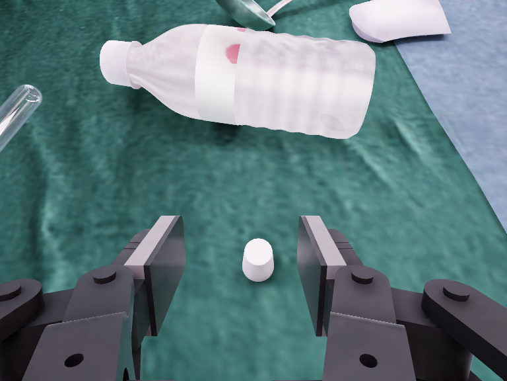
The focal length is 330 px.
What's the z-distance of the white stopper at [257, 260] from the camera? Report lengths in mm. About 181 millimeters.
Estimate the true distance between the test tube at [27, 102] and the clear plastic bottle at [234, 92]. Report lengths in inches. Approximately 6.8 inches.
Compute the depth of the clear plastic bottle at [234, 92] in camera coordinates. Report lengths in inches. That's 8.5 inches.
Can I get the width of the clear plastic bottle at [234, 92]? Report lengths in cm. Around 6.3 centimeters across.
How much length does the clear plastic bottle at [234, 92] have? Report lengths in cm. Around 17.1 centimeters long.
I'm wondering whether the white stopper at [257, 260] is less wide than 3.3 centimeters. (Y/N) Y.
